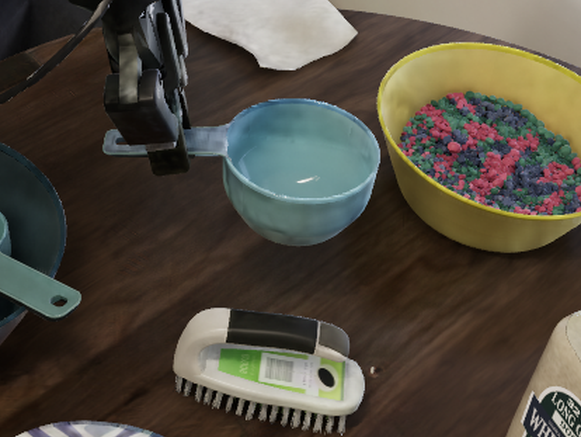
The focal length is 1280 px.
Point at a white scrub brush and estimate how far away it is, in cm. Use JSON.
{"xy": [294, 361], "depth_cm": 72.4}
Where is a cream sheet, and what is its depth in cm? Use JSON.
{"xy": [317, 31], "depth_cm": 100.2}
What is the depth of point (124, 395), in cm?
72.8
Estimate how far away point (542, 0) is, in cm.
157.5
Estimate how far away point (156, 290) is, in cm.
79.1
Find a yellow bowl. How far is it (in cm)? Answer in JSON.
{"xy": [548, 100], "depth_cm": 91.3}
